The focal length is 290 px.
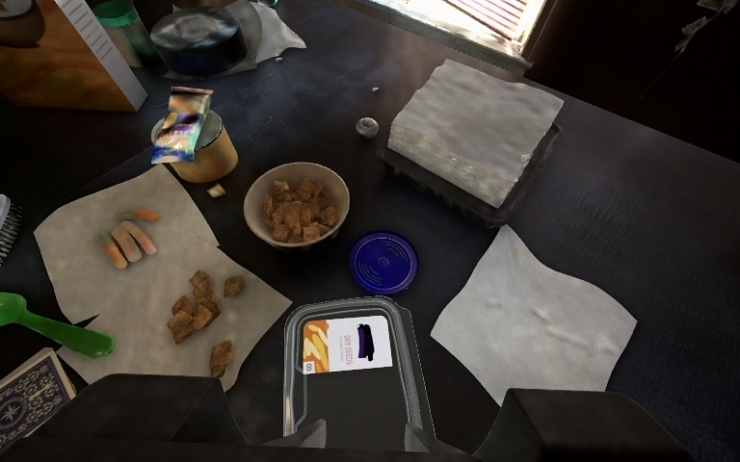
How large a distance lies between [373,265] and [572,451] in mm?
317

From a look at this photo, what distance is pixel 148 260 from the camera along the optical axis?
0.345 metres

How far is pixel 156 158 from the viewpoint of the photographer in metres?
0.343

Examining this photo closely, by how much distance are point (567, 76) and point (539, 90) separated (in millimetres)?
784

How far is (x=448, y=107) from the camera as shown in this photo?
1.255ft

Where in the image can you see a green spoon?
(15, 310)

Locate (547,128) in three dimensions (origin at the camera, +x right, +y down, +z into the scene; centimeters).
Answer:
(23.2, -13.4, 38.4)

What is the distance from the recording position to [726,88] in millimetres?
788

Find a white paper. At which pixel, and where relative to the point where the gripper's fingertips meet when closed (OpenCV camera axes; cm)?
[248,306], offset (-13.1, -1.1, 18.3)

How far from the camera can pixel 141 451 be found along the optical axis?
0.034m

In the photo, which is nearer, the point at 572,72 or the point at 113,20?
the point at 113,20

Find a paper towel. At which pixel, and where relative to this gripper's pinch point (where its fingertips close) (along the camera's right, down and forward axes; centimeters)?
(98,287), offset (-29.8, -3.1, 18.7)

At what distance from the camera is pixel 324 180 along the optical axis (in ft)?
1.176

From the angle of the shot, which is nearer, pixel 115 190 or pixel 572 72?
pixel 115 190

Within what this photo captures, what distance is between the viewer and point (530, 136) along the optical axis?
0.356 m

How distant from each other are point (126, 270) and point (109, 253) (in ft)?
0.095

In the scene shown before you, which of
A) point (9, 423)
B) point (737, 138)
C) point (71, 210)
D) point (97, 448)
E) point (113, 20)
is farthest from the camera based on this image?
point (737, 138)

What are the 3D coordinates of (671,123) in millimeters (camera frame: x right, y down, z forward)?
(928, -331, 906)

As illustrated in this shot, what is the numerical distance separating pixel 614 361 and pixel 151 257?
1.718 ft

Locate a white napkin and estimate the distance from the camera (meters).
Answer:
(561, 335), 0.318 meters

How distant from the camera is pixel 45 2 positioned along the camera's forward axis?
35.0 centimetres
